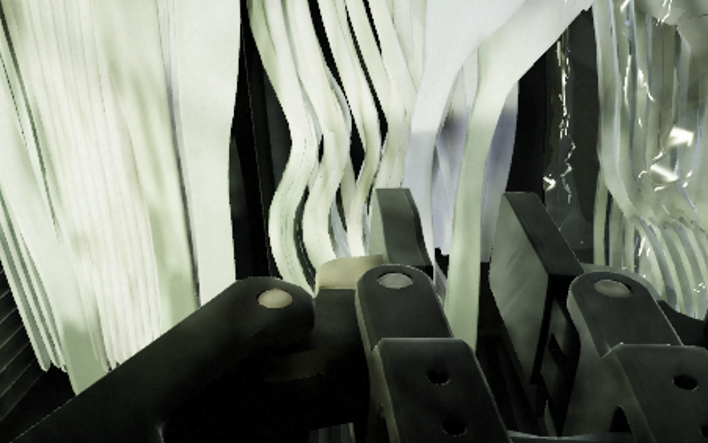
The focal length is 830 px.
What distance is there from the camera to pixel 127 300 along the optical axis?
0.818 ft

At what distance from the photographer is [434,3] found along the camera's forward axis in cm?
20.2

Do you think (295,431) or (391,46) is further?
(391,46)

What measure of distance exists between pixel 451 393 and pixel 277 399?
0.121 ft

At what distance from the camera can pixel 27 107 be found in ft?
0.713

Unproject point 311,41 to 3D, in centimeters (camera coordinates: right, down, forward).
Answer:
(-1.1, -4.6, 21.4)

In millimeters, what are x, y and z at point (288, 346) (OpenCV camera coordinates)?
(-9, 18, 115)

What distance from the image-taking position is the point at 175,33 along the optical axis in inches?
8.06

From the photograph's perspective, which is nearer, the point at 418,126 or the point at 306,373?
the point at 306,373

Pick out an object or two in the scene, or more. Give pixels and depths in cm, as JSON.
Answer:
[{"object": "white knife", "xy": [197, 3], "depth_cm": 20.2}]

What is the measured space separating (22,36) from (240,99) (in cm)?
7.3

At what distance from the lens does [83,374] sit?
0.847 feet

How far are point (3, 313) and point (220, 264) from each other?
0.230ft

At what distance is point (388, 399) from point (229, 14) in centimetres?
13.5

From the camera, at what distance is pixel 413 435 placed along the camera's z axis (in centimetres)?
8.6

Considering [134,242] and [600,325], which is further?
[134,242]

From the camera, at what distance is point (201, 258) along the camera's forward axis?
0.236 meters

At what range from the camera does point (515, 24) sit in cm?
21.2
